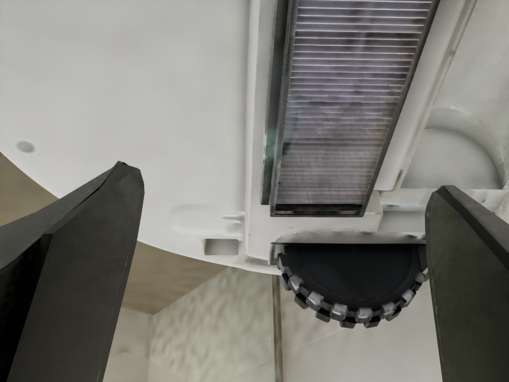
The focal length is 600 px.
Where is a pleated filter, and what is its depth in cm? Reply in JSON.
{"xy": [315, 136], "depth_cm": 21.1}
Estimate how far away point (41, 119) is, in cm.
23.6
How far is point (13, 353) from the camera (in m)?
0.085
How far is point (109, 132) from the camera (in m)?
0.242
